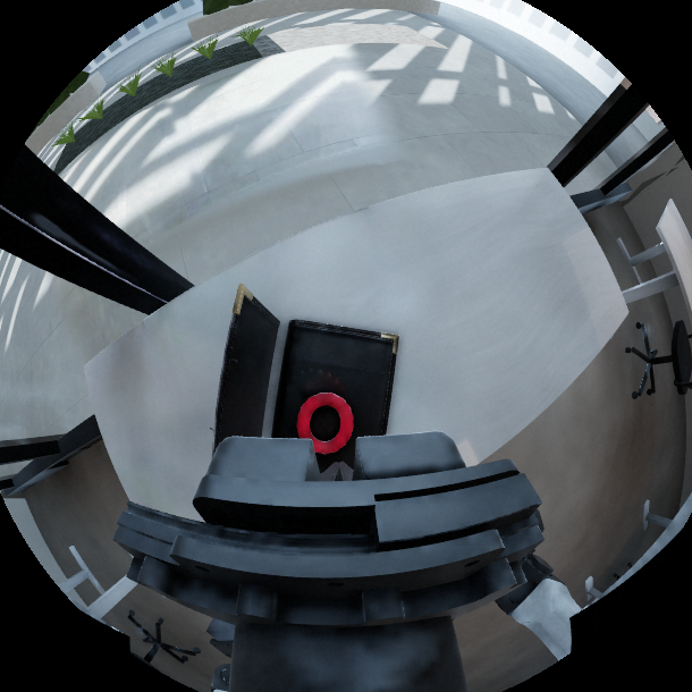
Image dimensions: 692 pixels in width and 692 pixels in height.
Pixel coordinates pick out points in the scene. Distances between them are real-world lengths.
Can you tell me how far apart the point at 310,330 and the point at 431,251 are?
228 millimetres

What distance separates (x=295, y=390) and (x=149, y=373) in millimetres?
253

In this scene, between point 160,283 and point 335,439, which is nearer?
point 335,439

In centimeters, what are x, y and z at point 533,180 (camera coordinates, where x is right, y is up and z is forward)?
(45.2, 39.7, 43.0)

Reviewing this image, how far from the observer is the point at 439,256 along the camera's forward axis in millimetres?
385

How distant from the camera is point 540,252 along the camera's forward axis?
0.40 metres

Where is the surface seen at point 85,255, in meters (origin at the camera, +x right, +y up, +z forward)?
(-0.313, 0.106, 0.191)

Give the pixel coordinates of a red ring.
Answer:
(343,414)

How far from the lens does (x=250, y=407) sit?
268mm

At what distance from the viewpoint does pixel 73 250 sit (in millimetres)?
168

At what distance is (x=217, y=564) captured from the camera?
24 mm

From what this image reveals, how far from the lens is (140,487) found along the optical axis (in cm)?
31.5

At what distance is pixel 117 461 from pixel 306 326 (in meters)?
0.44

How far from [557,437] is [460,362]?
4.393ft

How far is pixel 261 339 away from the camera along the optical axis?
0.917 ft

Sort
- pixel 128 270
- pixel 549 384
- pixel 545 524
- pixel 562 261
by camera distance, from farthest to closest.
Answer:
1. pixel 545 524
2. pixel 562 261
3. pixel 549 384
4. pixel 128 270

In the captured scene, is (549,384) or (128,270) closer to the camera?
(128,270)

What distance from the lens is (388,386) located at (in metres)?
0.35
